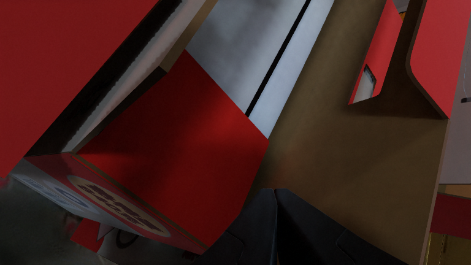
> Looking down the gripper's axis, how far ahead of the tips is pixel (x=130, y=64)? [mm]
47 mm.
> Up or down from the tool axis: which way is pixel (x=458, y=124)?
Down.
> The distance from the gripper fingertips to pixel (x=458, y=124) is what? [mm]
254 mm.
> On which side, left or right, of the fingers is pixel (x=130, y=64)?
Left.
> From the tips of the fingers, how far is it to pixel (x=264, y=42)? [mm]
119 mm.
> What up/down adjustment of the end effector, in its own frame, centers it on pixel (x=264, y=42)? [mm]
Up: 45 mm.
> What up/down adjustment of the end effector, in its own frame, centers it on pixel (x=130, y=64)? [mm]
Up: 39 mm.
